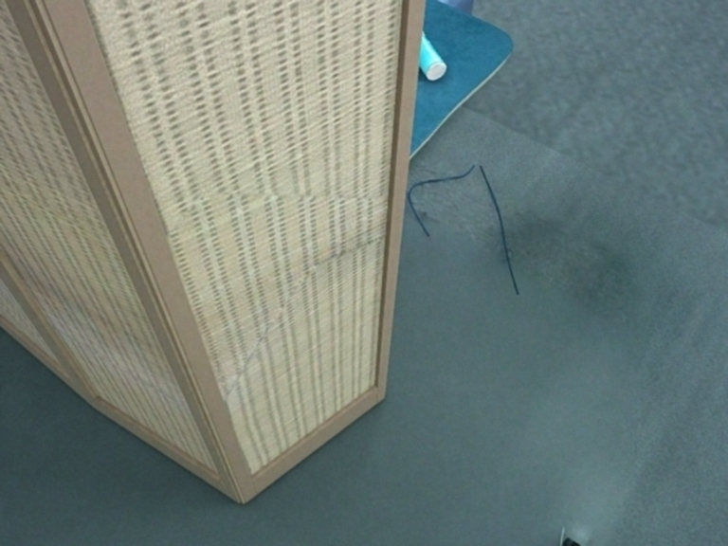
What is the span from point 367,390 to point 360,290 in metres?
0.465

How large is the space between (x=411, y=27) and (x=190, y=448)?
1073mm

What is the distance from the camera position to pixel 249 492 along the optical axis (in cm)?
167.6

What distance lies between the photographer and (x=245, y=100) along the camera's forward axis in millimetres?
846

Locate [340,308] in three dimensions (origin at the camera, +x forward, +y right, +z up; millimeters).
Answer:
(1375, -43, -66)

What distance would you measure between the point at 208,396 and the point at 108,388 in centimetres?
48.6

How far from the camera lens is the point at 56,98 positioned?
0.701 meters

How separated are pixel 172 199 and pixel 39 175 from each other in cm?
17.9

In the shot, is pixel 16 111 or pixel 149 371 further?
pixel 149 371

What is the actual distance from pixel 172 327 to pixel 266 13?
0.469 m

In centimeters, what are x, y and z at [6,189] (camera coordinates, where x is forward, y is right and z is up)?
(102.3, -49.6, 11.6)

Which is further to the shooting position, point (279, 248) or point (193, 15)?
point (279, 248)

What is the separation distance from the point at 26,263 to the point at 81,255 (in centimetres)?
25.8

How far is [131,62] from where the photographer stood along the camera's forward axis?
0.714 meters

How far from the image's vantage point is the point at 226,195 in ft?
3.083

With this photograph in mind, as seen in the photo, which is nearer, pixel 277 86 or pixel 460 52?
pixel 277 86

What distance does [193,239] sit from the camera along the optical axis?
3.140 ft

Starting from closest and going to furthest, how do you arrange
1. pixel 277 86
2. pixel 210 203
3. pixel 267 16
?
pixel 267 16
pixel 277 86
pixel 210 203

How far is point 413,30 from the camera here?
0.937 m

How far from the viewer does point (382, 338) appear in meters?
1.580

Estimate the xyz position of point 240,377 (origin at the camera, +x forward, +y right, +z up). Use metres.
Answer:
(1.299, -0.218, -0.184)

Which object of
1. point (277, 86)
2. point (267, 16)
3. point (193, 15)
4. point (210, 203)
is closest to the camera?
point (193, 15)

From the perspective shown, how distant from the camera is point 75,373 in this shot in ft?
5.378
